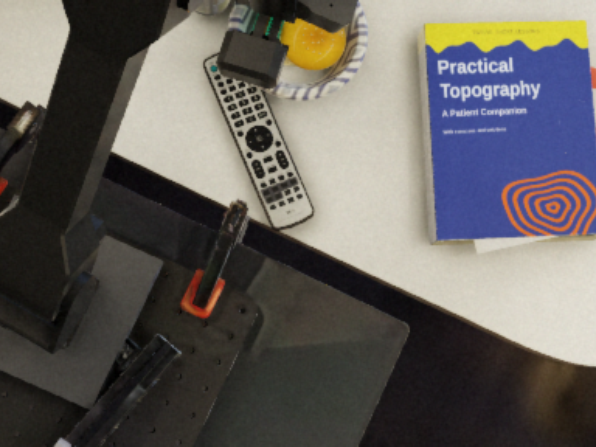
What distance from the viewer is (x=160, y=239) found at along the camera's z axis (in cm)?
82.7

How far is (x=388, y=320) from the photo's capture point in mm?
827

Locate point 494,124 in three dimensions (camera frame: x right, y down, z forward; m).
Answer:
(0.212, -0.107, 0.969)

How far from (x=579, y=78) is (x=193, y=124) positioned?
1.402 feet

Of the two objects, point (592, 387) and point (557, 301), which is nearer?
point (557, 301)

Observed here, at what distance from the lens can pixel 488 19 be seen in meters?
1.03

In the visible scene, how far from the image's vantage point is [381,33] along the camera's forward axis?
1.02m

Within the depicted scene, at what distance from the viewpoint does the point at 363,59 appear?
1016 millimetres

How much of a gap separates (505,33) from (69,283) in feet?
1.90

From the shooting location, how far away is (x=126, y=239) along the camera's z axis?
2.708 feet

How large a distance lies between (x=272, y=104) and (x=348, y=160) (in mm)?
105

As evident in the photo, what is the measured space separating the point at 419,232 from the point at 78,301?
0.44 m

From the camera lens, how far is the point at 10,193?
81.4 centimetres

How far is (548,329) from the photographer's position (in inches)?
38.70

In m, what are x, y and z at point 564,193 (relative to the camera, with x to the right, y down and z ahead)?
(0.286, -0.032, 0.960)

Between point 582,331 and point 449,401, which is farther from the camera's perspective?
point 449,401

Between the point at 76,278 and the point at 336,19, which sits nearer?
the point at 76,278
